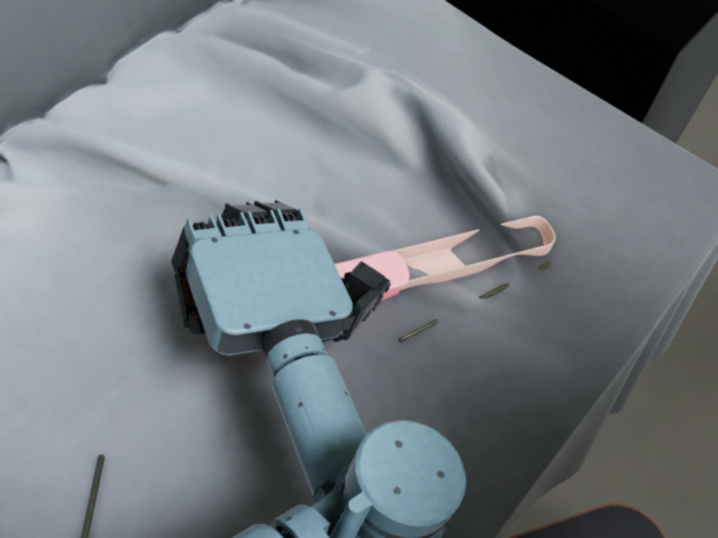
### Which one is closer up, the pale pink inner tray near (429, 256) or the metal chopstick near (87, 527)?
metal chopstick

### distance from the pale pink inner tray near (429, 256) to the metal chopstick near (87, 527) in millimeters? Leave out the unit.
393

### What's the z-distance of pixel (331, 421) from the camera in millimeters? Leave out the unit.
542

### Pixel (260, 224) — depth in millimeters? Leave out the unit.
655

